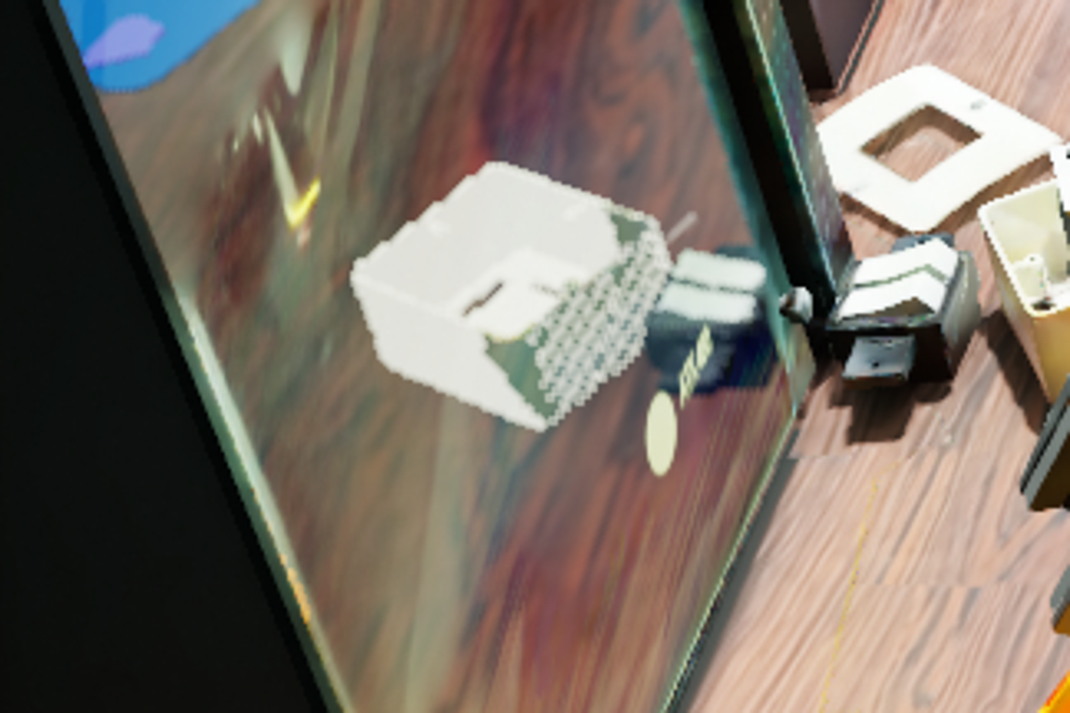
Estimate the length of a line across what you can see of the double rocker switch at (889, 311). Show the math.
Actual span ≈ 4.8 cm
Edges: (832, 311), (980, 311)
Span in the image = 980 - 832 = 148 px
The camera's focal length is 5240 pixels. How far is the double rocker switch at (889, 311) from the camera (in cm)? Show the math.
Distance from the camera = focal length · actual span / span in the image = 5240 · 4.8 / 148 = 169.9 cm
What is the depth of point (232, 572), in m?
1.282
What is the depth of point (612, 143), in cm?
146.7
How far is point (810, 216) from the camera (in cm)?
158.3
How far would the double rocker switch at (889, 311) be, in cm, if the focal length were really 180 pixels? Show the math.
Distance from the camera = focal length · actual span / span in the image = 180 · 4.8 / 148 = 5.8 cm
